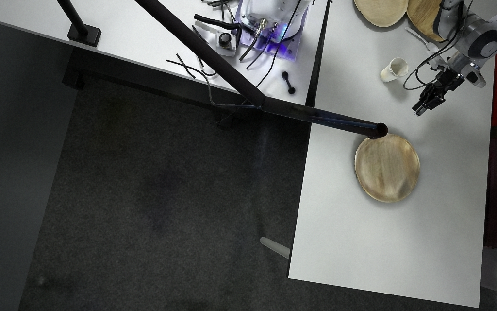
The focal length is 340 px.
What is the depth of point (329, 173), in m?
1.252
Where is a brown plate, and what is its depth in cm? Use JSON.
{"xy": [374, 167], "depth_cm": 128.1}
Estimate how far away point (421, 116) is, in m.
1.346
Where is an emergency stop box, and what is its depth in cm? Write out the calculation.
Position in the image: (227, 40)
Endpoints: (215, 41), (235, 45)
Span in pixels = √((235 - 215)² + (45 - 41)²) = 20 px
True span ≈ 7.2 cm
Distance = focal length · true span / span in pixels = 340 · 7.2 / 20 = 122.4 cm
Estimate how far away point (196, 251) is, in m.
1.846
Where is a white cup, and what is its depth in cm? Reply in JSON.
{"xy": [400, 68], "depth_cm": 129.0}
